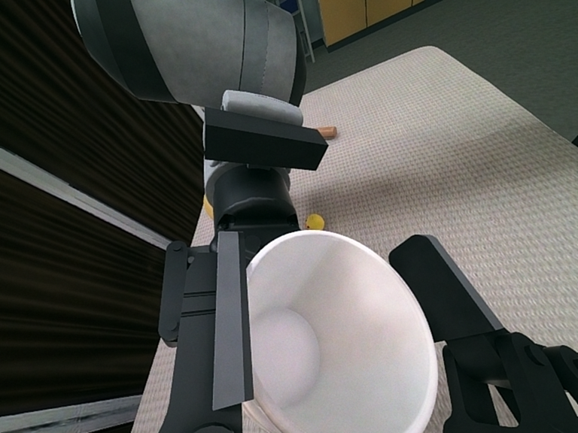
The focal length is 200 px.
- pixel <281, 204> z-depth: 16.1 cm
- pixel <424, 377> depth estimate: 6.5 cm
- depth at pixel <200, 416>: 3.4 cm
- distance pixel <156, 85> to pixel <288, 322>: 21.2 cm
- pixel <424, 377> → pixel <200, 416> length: 7.0 cm
